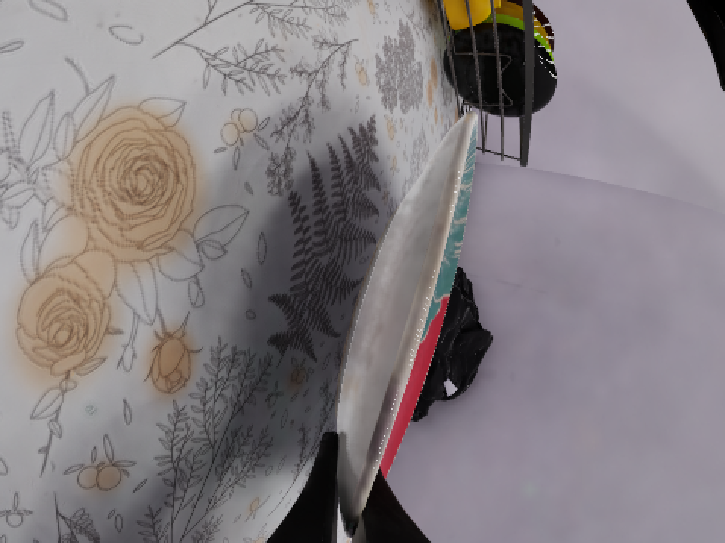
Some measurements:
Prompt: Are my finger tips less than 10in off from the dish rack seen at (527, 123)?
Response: No.

